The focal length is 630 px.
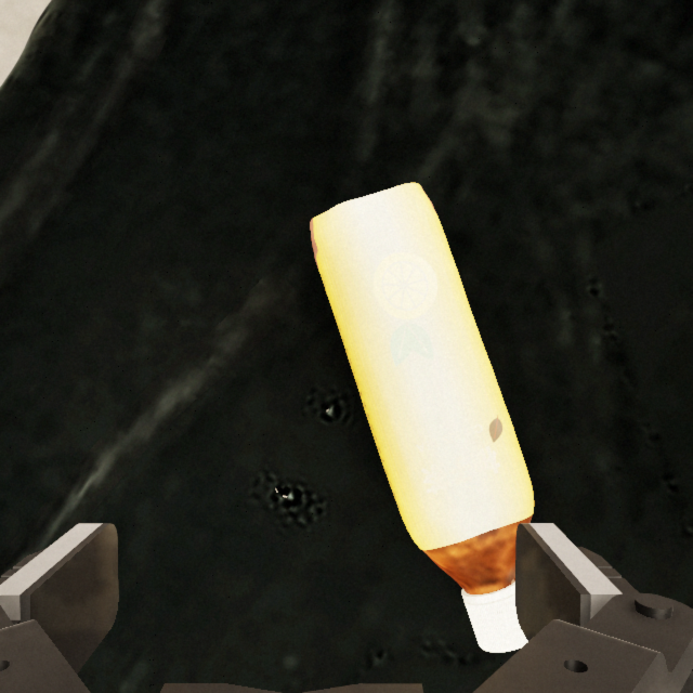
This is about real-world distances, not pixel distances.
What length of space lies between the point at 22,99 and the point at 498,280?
283 mm

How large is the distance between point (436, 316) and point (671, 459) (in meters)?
0.151

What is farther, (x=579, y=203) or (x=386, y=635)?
(x=579, y=203)

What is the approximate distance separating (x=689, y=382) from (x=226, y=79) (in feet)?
0.971

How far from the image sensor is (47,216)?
0.348 m

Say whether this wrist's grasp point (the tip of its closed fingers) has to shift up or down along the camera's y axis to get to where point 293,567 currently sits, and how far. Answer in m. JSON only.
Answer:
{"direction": "down", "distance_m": 0.065}

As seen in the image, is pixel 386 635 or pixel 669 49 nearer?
pixel 386 635

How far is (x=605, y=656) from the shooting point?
0.070 m

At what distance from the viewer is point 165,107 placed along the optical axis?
0.353 metres

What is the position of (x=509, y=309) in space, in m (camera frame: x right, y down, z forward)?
(0.086, -0.020, 0.333)

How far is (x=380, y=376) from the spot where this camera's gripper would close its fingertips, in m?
0.137

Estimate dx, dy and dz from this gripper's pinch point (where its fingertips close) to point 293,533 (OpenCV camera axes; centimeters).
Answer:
(-2.0, 4.8, 18.1)

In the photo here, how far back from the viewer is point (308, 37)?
0.355m

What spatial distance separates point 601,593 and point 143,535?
0.902ft

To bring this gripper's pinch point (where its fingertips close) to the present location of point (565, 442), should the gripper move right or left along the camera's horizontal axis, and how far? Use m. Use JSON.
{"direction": "right", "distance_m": 0.118}

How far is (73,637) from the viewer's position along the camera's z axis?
0.114 meters

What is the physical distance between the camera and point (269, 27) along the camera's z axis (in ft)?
1.170

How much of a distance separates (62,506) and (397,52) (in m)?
0.303

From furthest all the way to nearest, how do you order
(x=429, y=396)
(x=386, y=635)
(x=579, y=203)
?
(x=579, y=203) → (x=386, y=635) → (x=429, y=396)

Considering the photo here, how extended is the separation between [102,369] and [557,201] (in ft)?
0.847

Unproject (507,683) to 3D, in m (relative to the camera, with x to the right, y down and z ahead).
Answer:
(0.016, 0.034, 0.064)

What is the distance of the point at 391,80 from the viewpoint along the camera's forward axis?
13.79 inches

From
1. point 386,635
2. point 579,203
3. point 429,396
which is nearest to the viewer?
point 429,396

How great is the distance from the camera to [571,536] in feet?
1.044

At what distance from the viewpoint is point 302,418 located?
330 millimetres

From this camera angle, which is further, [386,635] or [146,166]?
[146,166]

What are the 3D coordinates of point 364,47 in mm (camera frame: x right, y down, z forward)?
(10, -167, 353)
